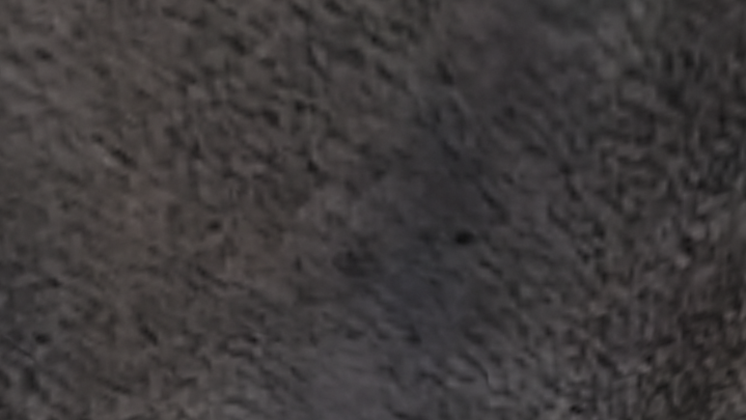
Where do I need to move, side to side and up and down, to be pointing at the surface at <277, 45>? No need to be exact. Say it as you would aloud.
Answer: One centimetre left; four centimetres up
